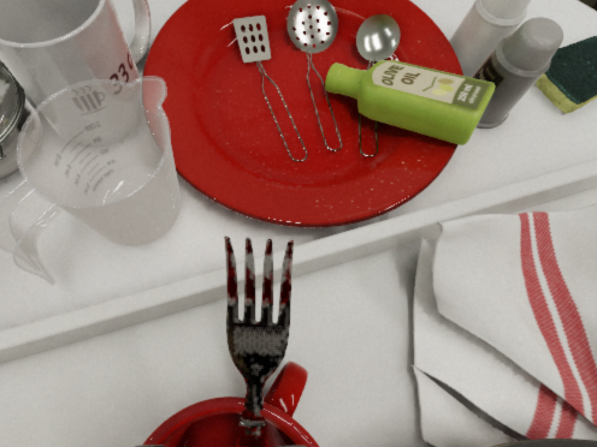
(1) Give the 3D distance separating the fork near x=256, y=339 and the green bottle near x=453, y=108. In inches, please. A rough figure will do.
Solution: 9 in
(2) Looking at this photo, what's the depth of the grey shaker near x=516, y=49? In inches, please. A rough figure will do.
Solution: 10 in
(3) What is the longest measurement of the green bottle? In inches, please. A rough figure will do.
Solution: 5 in
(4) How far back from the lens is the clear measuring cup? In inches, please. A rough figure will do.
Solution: 9 in
